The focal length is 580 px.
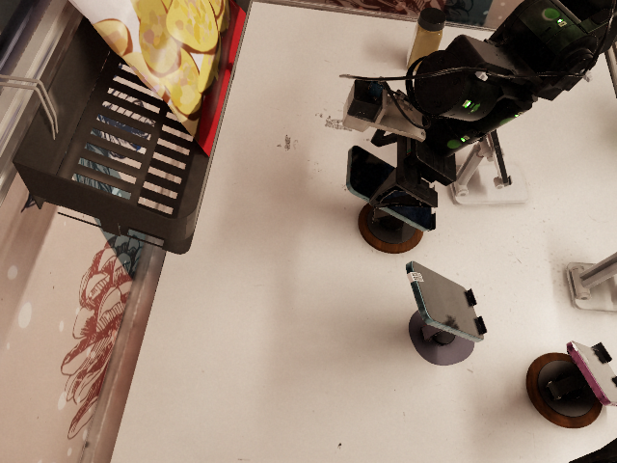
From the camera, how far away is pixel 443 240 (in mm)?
839

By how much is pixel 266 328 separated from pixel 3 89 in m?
0.453

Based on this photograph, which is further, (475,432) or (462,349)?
(462,349)

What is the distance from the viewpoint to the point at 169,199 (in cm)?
44.8

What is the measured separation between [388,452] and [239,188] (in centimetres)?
41.7

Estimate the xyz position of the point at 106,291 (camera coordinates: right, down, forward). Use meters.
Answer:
(-0.247, 0.074, 0.716)

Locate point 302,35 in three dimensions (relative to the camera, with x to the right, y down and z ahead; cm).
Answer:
(-1.1, -35.3, 105.0)

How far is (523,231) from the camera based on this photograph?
0.858m

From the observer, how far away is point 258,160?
2.924 ft

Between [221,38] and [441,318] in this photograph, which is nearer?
[221,38]

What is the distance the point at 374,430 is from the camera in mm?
689

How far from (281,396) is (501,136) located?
55.7cm

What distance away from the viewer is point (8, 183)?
37.4 centimetres

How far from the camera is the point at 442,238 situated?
2.756 feet

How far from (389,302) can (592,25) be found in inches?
15.95

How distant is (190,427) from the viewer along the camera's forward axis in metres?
0.676
